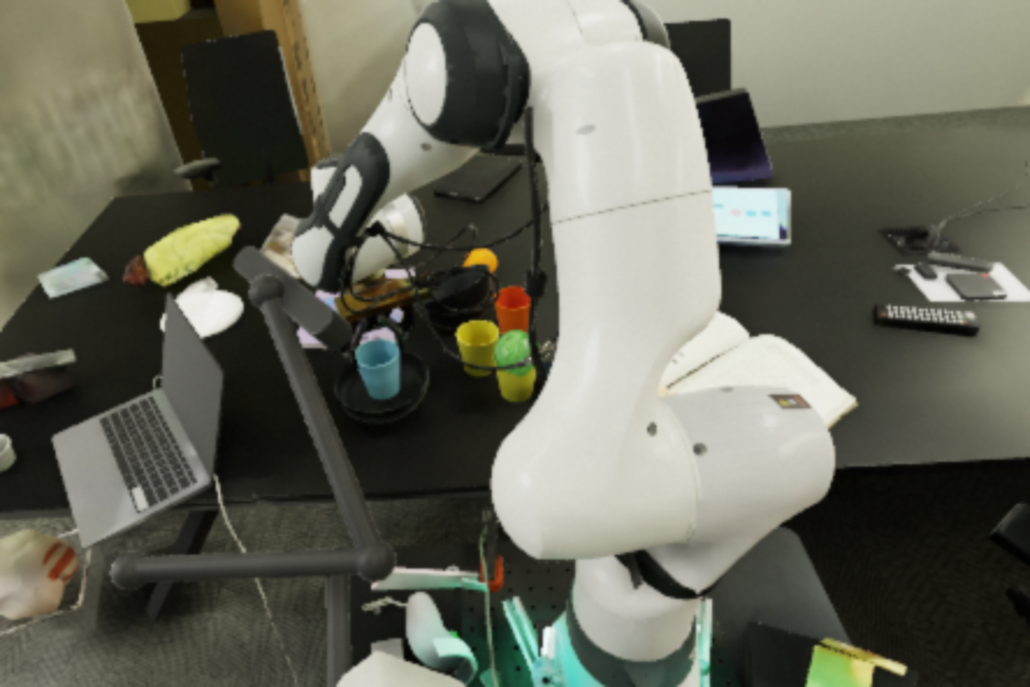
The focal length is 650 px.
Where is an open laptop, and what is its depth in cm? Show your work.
Position in the image: (172, 460)
Edge pixels: (76, 530), (215, 357)
Apparent size = sqrt((215 - 76)**2 + (530 - 357)**2) = 222 px
Real size ~ 34.5 cm
Distance = focal length * real size / apparent size = 650 * 34.5 / 222 = 101.0 cm
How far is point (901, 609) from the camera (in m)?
1.543
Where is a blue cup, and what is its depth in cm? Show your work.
Position in the image: (372, 353)
Edge pixels: (376, 338), (376, 398)
Apparent size = 398 - 338 = 60 px
Real size ~ 10.5 cm
Distance = focal length * real size / apparent size = 650 * 10.5 / 60 = 113.8 cm
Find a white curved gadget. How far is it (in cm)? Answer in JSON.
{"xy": [428, 644], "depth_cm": 73.1}
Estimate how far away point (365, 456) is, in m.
1.078
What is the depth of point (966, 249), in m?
1.384
